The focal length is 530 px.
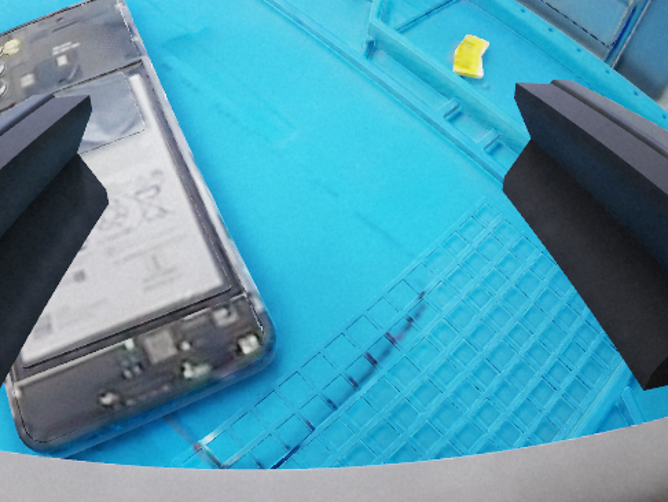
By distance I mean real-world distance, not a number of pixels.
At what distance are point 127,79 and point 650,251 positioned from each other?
0.548 ft

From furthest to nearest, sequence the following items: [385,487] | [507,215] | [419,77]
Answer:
[419,77] > [507,215] > [385,487]

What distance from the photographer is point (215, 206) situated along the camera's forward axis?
0.15 metres

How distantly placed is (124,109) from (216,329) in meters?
0.08

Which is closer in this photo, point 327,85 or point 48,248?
point 48,248

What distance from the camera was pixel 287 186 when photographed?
163 mm

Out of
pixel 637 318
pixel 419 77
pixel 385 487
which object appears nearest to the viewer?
pixel 385 487

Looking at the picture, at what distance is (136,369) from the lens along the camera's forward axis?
0.12 m

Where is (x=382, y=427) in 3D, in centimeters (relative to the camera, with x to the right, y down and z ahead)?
(1.3, 4.5, 13.1)

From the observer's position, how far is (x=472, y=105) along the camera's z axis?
177mm

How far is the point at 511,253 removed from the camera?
15.8 centimetres

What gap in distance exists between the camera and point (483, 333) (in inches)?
5.71

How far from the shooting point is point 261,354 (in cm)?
12.8

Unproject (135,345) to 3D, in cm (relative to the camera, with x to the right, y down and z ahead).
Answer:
(-5.0, 2.5, 12.6)

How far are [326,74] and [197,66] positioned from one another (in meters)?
0.05

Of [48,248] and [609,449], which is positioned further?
[48,248]

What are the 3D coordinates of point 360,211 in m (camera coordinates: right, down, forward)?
(0.008, -0.012, 0.161)

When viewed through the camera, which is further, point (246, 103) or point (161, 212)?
point (246, 103)

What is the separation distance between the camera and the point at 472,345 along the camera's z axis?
143 millimetres

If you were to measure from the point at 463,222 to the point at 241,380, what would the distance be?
0.268 feet

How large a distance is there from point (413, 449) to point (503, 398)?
2.9 centimetres

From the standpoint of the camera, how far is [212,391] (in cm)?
12.8

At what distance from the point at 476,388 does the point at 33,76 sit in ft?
0.60
